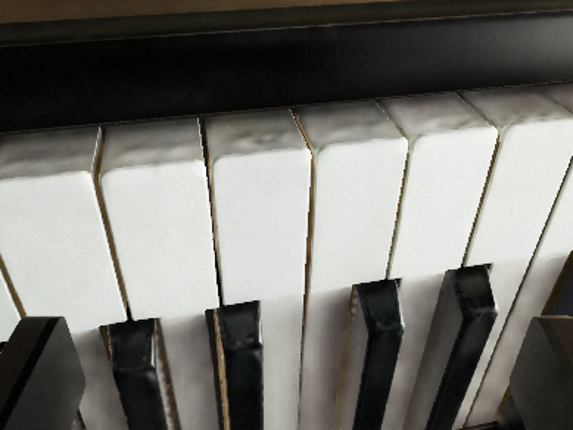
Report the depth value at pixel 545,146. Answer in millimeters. 129 millimeters
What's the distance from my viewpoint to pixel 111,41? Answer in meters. 0.111 meters
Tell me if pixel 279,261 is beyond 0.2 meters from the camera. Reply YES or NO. NO
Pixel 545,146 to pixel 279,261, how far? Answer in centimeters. 7.4 centimeters
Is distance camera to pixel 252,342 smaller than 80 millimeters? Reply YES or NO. NO
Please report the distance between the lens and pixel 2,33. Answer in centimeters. 10.7 centimeters
